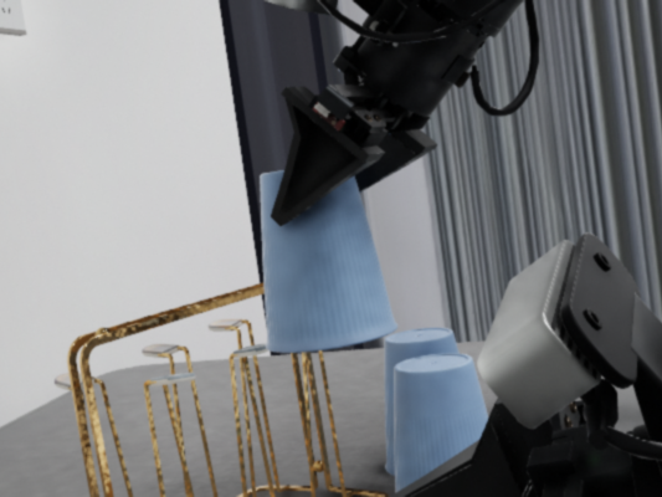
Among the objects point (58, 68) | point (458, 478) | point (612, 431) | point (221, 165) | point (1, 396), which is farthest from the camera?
point (221, 165)

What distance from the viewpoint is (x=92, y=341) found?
0.65 metres

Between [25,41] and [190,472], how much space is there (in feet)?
2.26

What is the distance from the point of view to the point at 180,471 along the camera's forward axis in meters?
0.97

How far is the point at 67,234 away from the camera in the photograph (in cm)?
144.0

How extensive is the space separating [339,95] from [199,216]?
1327mm

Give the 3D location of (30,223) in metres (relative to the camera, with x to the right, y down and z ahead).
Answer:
(-0.379, -0.032, 1.356)

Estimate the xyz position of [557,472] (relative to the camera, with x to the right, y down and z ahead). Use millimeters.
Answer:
(64, 63, 303)

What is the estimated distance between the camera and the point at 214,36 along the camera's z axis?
2025mm

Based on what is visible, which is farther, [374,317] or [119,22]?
[119,22]

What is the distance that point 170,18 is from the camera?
6.040 feet

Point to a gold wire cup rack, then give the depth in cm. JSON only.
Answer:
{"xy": [224, 326], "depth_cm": 83.1}

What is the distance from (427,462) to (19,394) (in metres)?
0.70

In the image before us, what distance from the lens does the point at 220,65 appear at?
2.04 meters

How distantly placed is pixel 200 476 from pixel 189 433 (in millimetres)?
158

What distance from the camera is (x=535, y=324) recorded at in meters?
0.26

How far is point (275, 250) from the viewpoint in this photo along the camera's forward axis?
648 mm

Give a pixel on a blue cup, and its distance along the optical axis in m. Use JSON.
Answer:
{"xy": [312, 314], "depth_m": 0.637}

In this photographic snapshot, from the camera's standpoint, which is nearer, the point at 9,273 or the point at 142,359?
the point at 9,273
